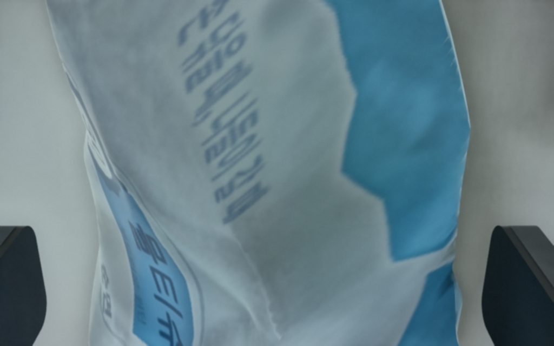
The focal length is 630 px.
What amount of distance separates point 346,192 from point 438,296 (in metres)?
0.034

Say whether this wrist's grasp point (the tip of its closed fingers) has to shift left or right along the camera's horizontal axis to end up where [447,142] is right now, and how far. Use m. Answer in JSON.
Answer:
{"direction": "right", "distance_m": 0.030}

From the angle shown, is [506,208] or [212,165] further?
[506,208]

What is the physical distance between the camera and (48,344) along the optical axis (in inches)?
6.84

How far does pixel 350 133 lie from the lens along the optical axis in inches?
3.59

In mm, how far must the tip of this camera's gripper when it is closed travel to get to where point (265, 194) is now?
40

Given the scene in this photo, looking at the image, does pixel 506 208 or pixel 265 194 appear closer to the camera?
pixel 265 194

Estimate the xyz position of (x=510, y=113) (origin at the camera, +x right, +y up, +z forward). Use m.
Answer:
(0.055, 0.014, 0.147)

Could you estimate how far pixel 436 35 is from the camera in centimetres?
9.1

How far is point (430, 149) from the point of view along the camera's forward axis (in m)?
0.098

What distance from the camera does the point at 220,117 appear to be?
0.281 ft

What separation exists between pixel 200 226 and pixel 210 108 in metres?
0.017

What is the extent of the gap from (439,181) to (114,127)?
0.170 ft

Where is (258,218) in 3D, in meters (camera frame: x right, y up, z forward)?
(-0.003, -0.006, 0.088)

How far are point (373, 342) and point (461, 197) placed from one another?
6.1 centimetres

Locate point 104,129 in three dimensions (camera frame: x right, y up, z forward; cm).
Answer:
(-2.5, 0.6, 9.1)

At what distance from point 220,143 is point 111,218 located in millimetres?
42

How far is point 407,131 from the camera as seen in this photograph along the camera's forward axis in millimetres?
95

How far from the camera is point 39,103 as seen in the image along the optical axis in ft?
0.479

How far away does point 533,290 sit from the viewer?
9.8cm

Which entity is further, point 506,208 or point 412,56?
point 506,208

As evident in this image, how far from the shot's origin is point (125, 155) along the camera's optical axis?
0.091m

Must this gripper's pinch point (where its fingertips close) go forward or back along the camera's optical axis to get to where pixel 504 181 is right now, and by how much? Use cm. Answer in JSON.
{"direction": "forward", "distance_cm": 2.9}

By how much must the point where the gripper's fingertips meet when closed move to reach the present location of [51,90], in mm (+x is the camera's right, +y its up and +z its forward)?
(-50, 35, 19)

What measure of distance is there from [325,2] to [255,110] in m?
0.019
